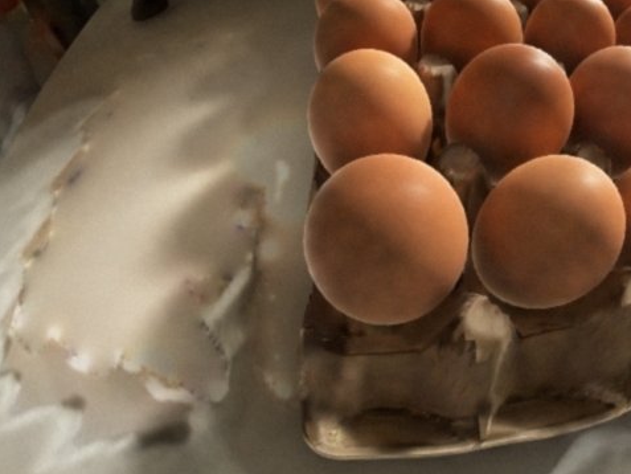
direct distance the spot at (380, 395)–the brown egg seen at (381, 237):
6.2 cm
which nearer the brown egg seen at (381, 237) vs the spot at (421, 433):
the brown egg seen at (381, 237)
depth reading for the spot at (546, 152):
10.6 cm
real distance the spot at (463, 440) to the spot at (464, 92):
10.1 cm
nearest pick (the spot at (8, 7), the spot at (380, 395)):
the spot at (380, 395)
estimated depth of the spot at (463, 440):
9.3 cm
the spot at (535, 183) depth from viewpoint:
8.7 cm
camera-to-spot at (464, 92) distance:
11.0 cm
